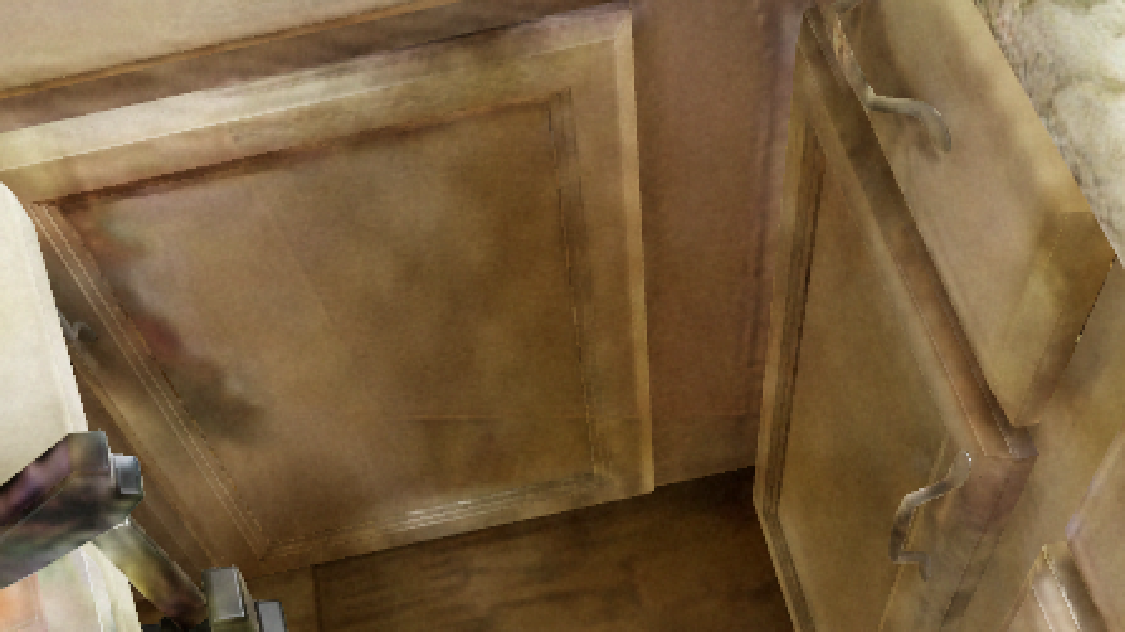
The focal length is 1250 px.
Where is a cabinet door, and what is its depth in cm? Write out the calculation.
Pixel: (300, 237)
Opposite edges: (75, 366), (641, 244)
Size in the image = sqrt((641 - 75)^2 + (366 - 244)^2) = 579 px
Actual size ≈ 41.5 cm
Distance = focal length * actual size / size in the image = 1250 * 41.5 / 579 = 89.6 cm
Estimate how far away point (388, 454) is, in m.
1.080
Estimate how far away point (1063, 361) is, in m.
0.488
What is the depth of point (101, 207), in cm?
78.5
